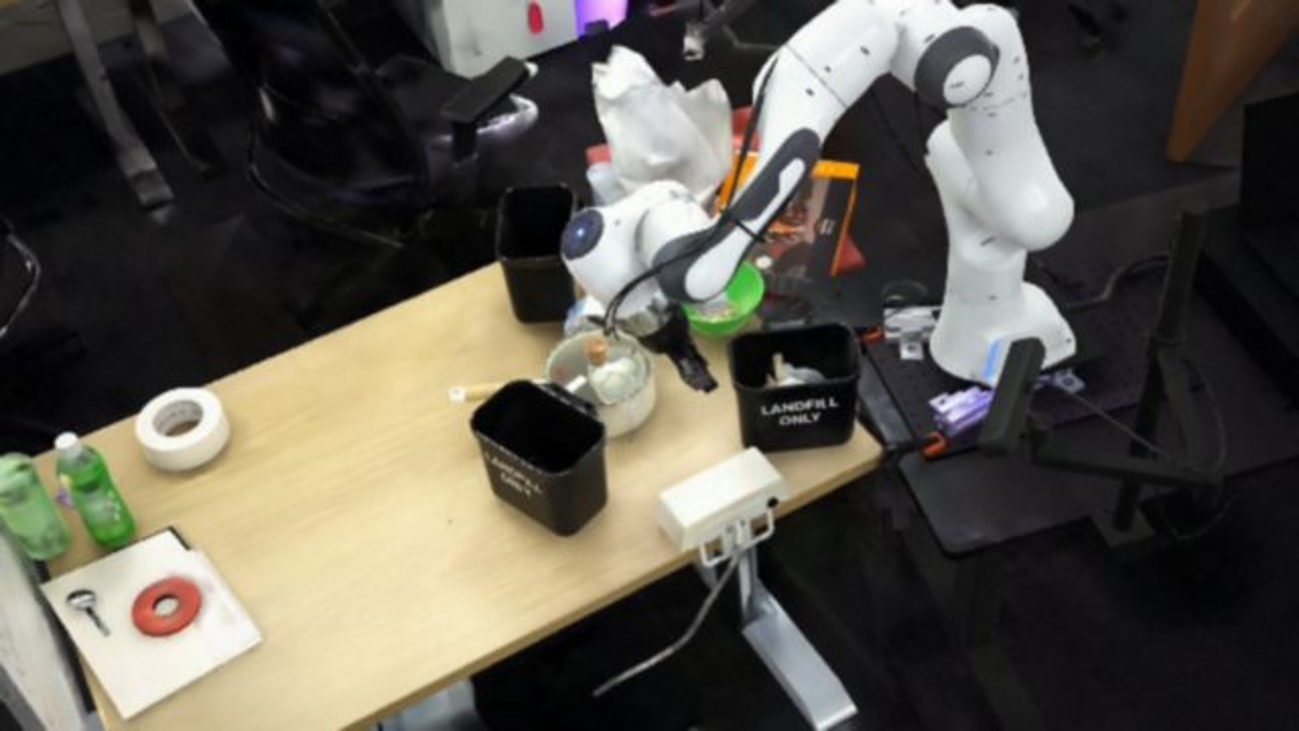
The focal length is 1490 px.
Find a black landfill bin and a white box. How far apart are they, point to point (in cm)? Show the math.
Black landfill bin: pixel (774, 415), depth ~ 217.6 cm
White box: pixel (703, 522), depth ~ 212.2 cm
Offset across the image ~ 18.5 cm
Depth offset = 217.6 - 212.2 = 5.4 cm
Total distance = sqrt(offset across the image**2 + depth offset**2) = sqrt(18.5**2 + 5.4**2) = 19.3 cm
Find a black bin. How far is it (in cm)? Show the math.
Location: (567, 449)
Opposite edges: (490, 396), (602, 508)
Size in pixels = sqrt((602 - 490)**2 + (508 - 396)**2) = 158 px
True size ~ 23.1 cm
Depth = focal length * true size / size in pixels = 1490 * 23.1 / 158 = 217.8 cm
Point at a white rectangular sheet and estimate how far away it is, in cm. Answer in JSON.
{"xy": [141, 658], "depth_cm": 207.8}
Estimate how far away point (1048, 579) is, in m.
2.96
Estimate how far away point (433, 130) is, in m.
3.52
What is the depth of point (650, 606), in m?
2.98
